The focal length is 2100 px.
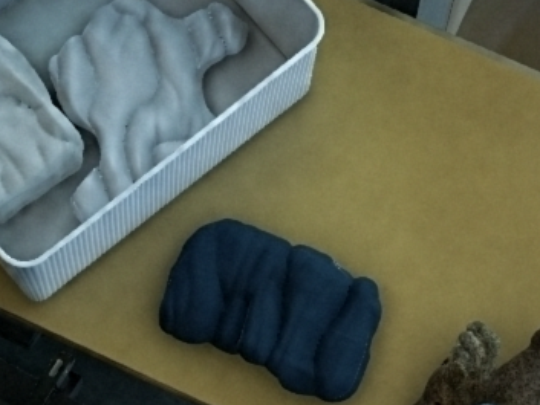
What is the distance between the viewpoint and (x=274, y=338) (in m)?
2.017

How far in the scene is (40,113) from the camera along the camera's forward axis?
6.740 ft

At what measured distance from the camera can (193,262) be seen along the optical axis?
80.42 inches

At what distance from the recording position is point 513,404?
1.994 meters

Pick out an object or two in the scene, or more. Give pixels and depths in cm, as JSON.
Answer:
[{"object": "white cloth", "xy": [11, 127], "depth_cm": 205.0}, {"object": "dark navy cloth", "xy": [236, 297], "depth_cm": 203.5}, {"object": "brown stuffed animal", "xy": [514, 378], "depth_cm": 199.2}]

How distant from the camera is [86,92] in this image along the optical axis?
210.1cm

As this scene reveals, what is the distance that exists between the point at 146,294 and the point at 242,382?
130 mm

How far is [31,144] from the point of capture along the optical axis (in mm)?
2044

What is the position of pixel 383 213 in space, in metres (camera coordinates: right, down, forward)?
(0.113, 0.011, 2.101)

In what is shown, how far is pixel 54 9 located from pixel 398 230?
420 millimetres

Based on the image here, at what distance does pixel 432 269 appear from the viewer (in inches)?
82.04

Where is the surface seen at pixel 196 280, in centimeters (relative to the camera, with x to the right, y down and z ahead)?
(-7.1, 7.6, 203.6)

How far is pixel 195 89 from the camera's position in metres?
2.102

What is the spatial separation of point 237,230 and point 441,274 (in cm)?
20.7

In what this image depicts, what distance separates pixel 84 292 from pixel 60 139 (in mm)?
154
